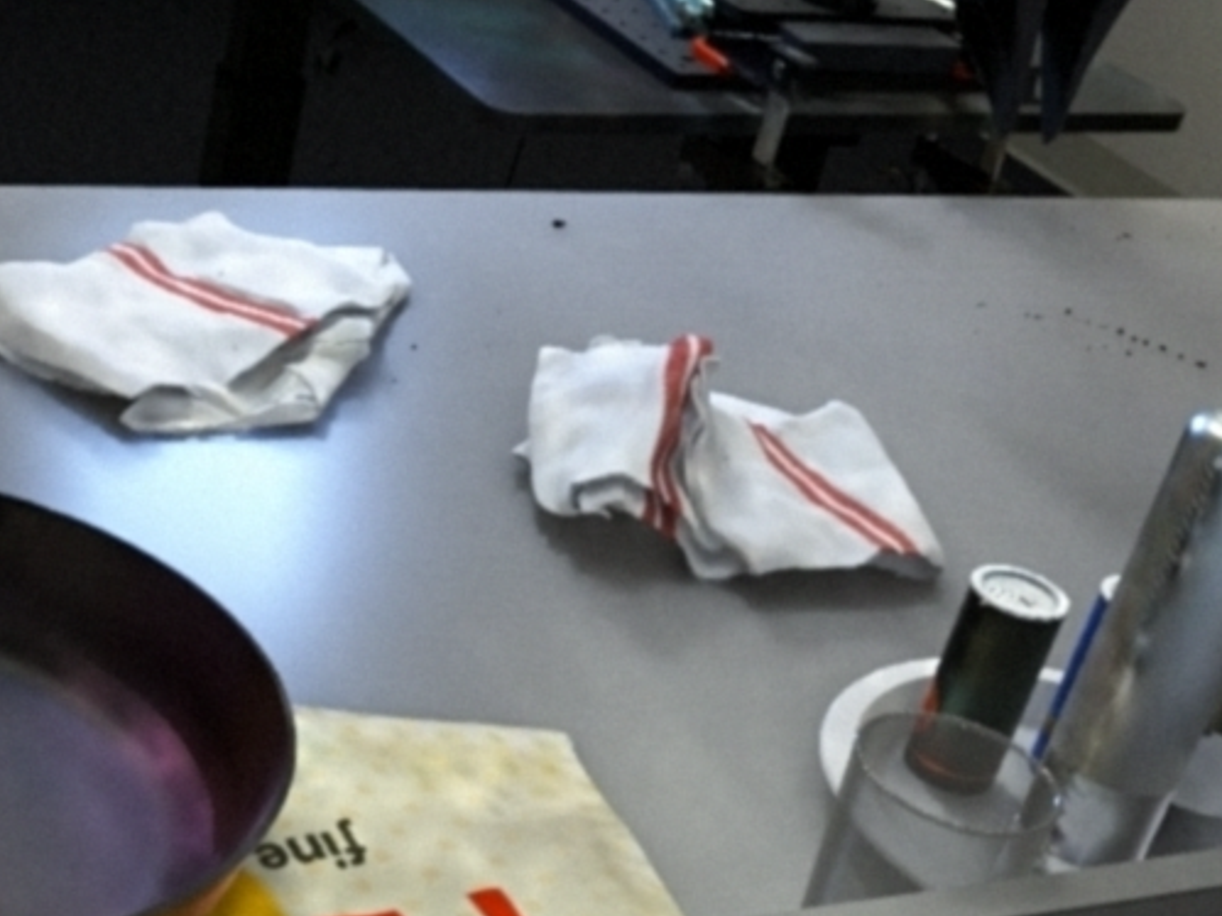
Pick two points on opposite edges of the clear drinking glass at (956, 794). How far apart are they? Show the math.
True size ≈ 7.6 cm
Opposite edges: (830, 812), (1055, 780)
Size in the image = sqrt((1055 - 830)^2 + (812 - 780)^2) = 227 px
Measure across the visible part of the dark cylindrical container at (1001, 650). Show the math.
True size ≈ 4.0 cm
Opposite edges: (950, 631), (1043, 667)
Size in the image = sqrt((1043 - 950)^2 + (667 - 631)^2) = 100 px
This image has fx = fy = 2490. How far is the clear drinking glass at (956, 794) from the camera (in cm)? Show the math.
Depth = focal length * true size / size in the image = 2490 * 7.6 / 227 = 83.4 cm
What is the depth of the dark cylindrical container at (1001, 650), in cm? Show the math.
Depth = focal length * true size / size in the image = 2490 * 4.0 / 100 = 99.6 cm
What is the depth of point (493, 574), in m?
1.139
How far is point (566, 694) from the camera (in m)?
1.063
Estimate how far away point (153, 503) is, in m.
1.133
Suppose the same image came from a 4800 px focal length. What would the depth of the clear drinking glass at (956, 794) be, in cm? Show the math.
Depth = focal length * true size / size in the image = 4800 * 7.6 / 227 = 160.7 cm
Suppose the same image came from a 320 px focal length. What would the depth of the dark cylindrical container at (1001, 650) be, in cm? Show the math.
Depth = focal length * true size / size in the image = 320 * 4.0 / 100 = 12.8 cm
